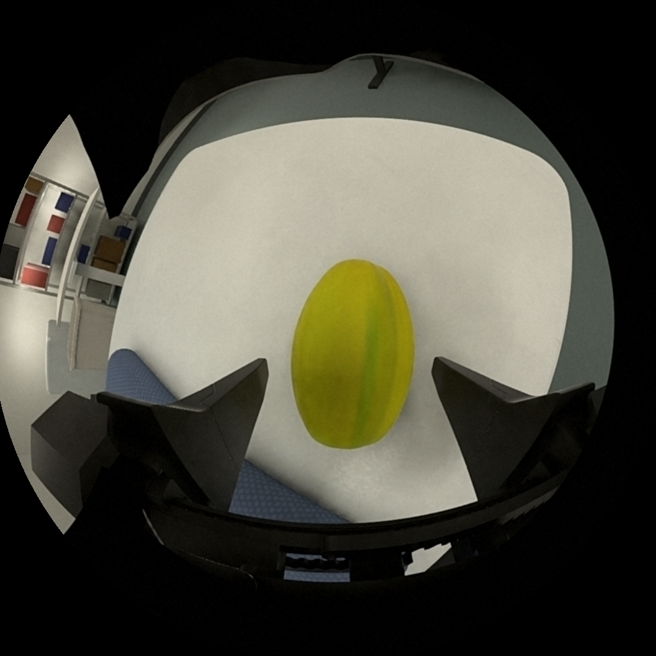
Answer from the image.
the yellow starfruit at 369,328 camera depth	9.2 cm.
the spot at 459,489 camera depth	11.8 cm.
the spot at 481,332 camera depth	12.9 cm.
the spot at 458,311 camera depth	13.6 cm.
the spot at 123,291 camera depth	31.4 cm.
